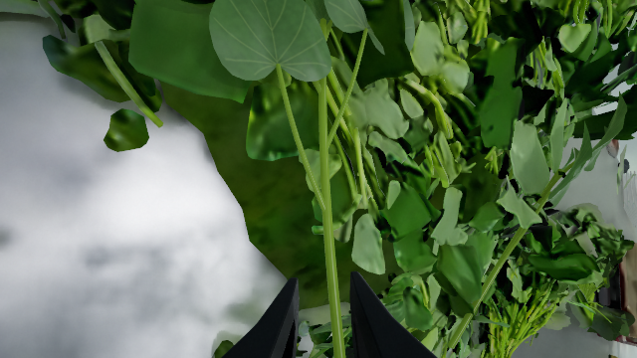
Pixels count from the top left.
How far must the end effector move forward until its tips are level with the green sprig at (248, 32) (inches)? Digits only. 2.3
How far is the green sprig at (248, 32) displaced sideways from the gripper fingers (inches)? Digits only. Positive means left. +1.4
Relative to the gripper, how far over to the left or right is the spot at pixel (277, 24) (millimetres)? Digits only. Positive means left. +25
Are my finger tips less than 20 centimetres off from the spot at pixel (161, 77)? yes
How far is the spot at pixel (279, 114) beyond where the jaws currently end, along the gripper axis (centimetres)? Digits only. 7.8
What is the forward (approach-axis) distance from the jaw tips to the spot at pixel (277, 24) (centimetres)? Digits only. 7.2
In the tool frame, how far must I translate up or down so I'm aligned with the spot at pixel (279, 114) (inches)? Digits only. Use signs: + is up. +2.2
